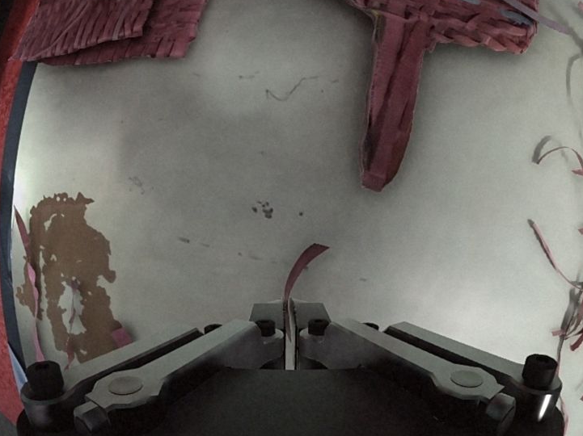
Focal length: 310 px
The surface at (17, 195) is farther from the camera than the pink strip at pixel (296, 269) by 7.6 cm.
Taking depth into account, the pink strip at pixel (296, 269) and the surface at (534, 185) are 17.2 cm apart.
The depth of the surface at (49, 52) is 18.1 cm.
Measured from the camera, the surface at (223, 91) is 18.7 cm away.
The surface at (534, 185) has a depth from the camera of 16.5 cm.
